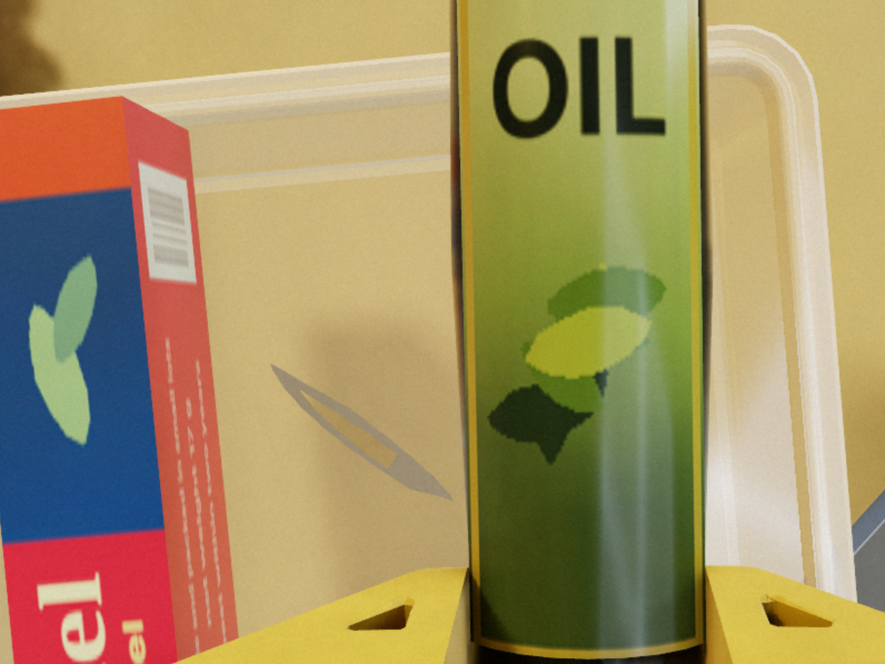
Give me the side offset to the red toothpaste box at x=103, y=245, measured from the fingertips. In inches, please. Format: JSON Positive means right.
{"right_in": -2}
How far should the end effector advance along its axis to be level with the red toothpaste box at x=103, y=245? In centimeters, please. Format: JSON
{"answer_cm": 4}
